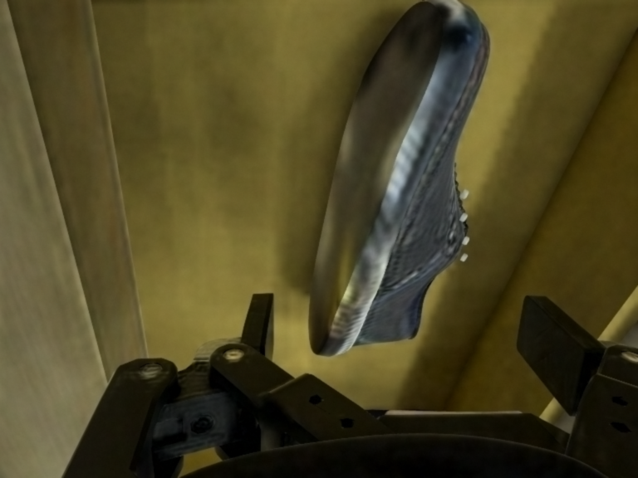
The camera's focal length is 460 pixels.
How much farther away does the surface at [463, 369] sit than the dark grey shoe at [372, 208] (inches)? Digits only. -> 8.2
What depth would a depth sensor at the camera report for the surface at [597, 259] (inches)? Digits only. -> 10.0
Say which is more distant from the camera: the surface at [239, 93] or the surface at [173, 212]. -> surface at [173, 212]
